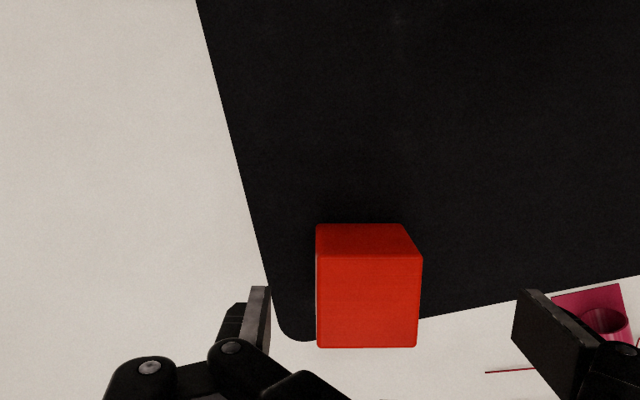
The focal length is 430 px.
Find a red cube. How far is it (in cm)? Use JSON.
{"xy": [375, 302], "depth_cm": 20.3}
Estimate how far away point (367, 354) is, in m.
0.270
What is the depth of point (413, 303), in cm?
20.4
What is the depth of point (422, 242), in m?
0.249
